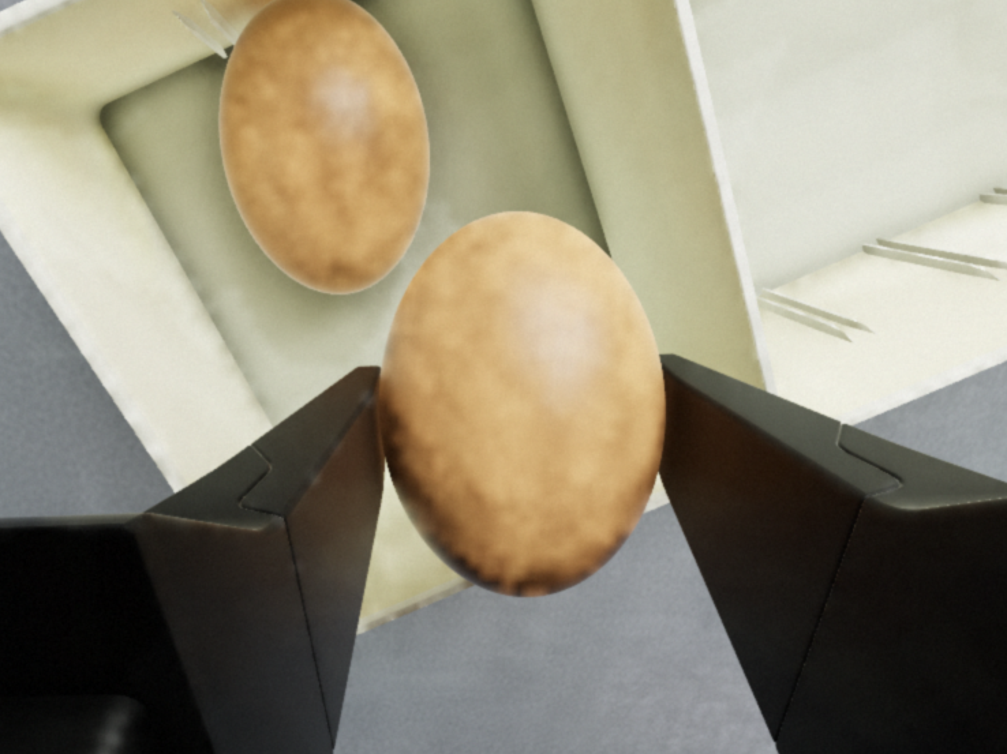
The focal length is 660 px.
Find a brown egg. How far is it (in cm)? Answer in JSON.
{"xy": [562, 342], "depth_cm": 8.2}
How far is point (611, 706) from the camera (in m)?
0.24
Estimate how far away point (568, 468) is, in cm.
8.4
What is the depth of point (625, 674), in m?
0.24
